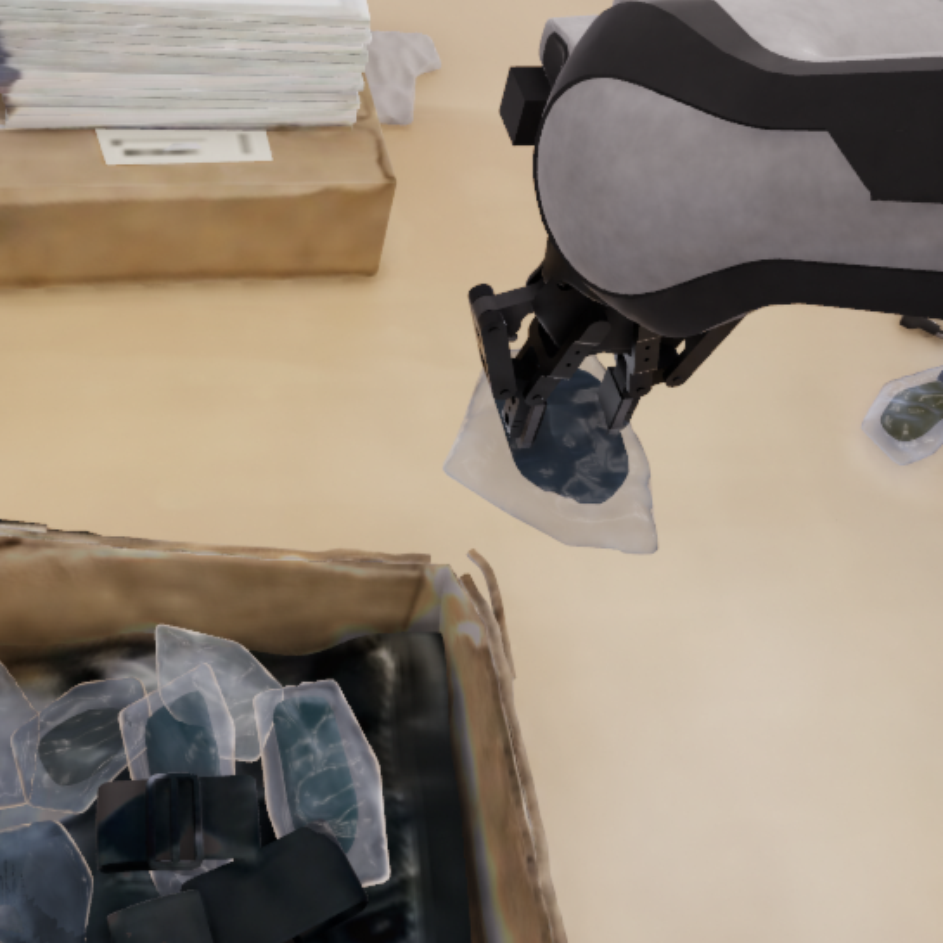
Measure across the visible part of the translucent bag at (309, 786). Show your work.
True size ~ 5.9 cm
Endpoints: (264, 791), (380, 779)
Size in the image = sqrt((380 - 264)**2 + (791 - 779)**2) = 117 px
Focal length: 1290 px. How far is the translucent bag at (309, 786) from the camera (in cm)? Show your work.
Distance from the camera = focal length * true size / size in the image = 1290 * 5.9 / 117 = 65.1 cm
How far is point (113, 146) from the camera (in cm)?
98.5
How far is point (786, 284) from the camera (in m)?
0.341
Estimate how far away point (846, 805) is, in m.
0.829
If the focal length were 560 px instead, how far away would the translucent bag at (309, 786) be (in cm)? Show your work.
Distance from the camera = focal length * true size / size in the image = 560 * 5.9 / 117 = 28.2 cm
